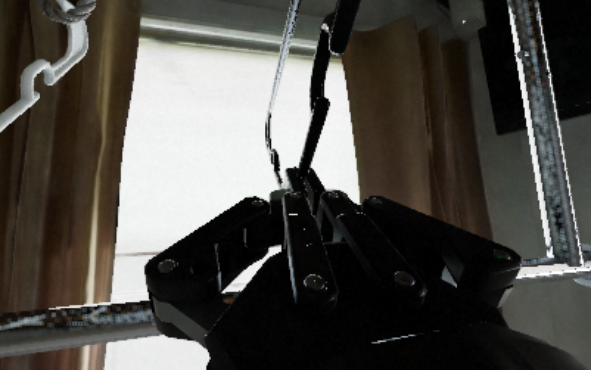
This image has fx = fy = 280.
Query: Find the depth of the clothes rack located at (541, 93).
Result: 291 mm
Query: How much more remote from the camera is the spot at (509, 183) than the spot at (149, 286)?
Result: 1548 mm
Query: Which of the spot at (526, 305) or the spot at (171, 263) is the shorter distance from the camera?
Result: the spot at (171, 263)
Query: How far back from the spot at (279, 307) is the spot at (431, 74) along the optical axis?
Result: 1217 mm
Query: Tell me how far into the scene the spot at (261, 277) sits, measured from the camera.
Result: 86 mm
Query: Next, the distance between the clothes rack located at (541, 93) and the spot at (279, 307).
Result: 349 mm
